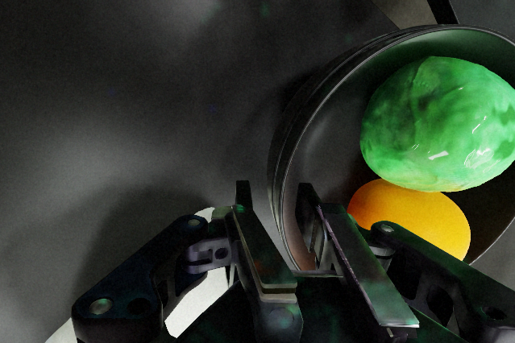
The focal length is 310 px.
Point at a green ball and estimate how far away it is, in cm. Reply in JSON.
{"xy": [431, 113], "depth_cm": 15.2}
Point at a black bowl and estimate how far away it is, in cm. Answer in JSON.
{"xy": [290, 119], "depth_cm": 16.4}
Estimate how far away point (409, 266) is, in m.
0.125
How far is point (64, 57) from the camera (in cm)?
18.3
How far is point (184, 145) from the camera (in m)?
0.220
